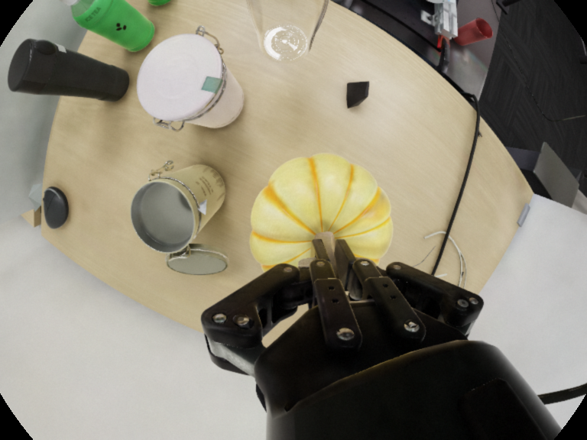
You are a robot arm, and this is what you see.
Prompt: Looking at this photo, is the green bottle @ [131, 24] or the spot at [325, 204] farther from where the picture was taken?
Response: green bottle @ [131, 24]

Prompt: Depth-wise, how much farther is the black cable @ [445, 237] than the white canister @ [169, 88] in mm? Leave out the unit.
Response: 252

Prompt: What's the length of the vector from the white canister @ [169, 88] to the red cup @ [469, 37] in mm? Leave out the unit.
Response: 632

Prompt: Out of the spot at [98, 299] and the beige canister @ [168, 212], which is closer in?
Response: beige canister @ [168, 212]

